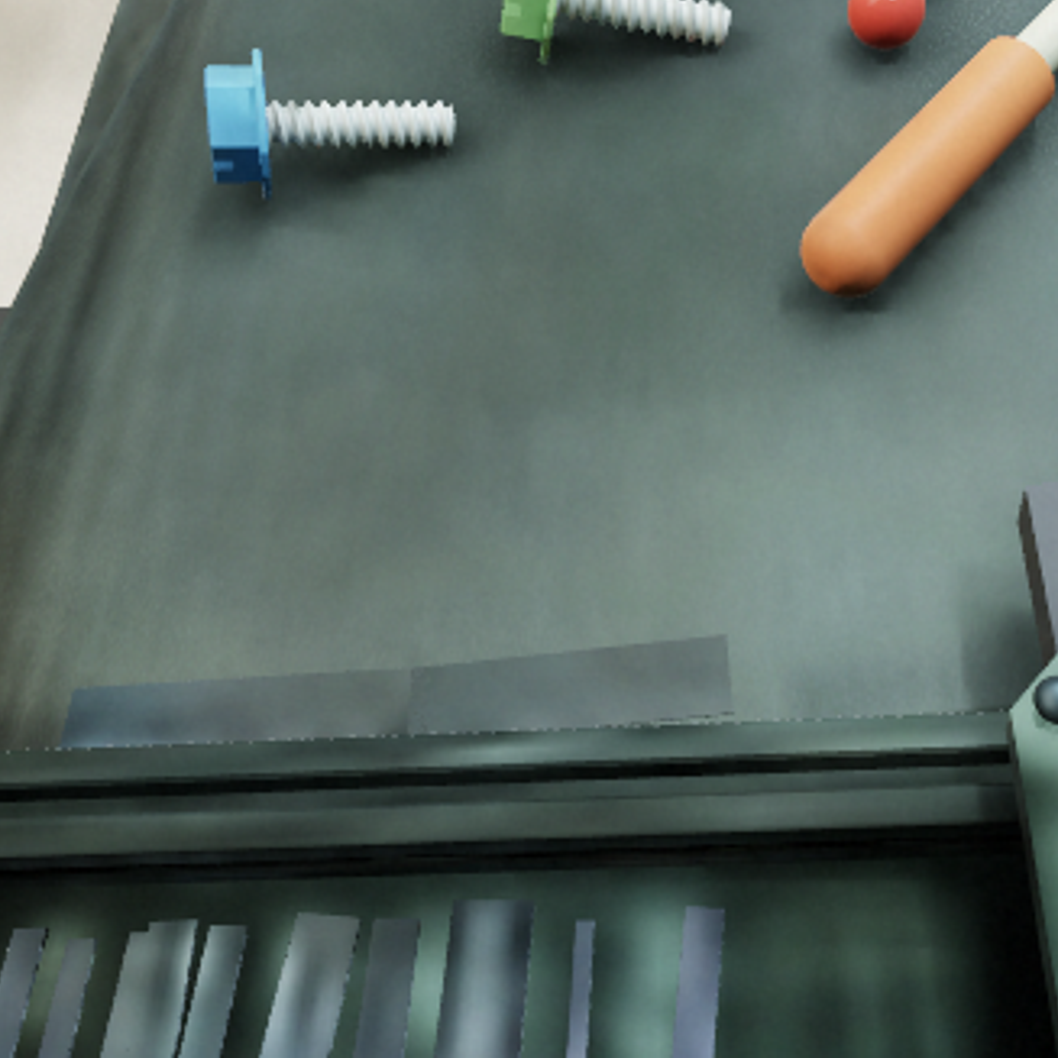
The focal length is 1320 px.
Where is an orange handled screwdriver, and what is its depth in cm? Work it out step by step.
Pixel: (965, 121)
Edge pixels: (964, 64), (1028, 125)
Size in the image = √((1028 − 964)² + (125 − 64)²) = 88 px
Real size ≈ 2.1 cm
Distance from the camera = focal length × real size ÷ size in the image = 1320 × 2.1 ÷ 88 = 31.5 cm
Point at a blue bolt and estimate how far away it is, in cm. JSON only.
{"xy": [247, 143], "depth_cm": 31.5}
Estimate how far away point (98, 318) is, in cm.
32.0
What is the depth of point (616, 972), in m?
0.230
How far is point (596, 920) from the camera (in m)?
0.235
